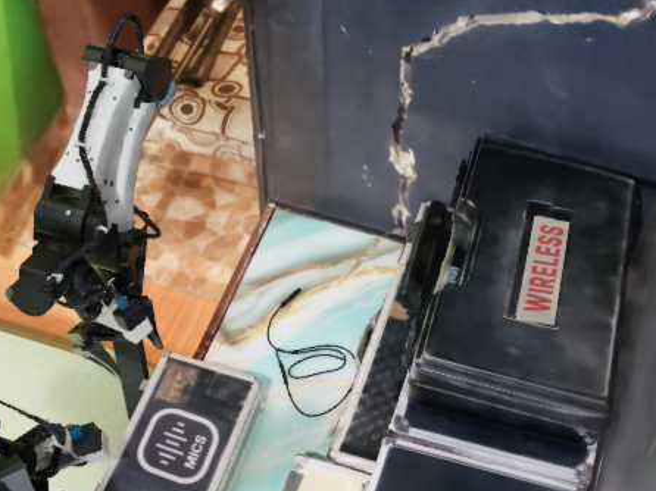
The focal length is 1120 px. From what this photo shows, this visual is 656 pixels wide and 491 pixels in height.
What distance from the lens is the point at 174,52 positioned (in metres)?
2.764

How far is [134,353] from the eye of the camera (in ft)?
6.294

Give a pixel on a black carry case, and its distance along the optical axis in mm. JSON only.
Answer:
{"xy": [555, 312], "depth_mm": 1403}

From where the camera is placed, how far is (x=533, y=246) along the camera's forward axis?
4.818ft

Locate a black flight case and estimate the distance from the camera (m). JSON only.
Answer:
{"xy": [534, 453], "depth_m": 1.378}

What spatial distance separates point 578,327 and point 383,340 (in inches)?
13.54

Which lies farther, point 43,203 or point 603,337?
point 43,203

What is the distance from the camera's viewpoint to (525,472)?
138.4 cm

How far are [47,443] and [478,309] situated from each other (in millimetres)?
558

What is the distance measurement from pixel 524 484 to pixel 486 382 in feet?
0.451

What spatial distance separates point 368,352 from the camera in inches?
64.09

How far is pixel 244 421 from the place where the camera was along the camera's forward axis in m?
1.550

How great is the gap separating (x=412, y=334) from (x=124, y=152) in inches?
20.67

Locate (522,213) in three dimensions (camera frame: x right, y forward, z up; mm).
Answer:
(263, 1504, 43)

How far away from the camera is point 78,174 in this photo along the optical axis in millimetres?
1505

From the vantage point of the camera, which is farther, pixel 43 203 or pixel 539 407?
pixel 43 203

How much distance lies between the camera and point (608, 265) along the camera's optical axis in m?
1.456

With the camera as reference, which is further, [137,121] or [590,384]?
[137,121]

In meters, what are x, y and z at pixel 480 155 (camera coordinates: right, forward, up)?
(0.214, 1.568, 0.127)
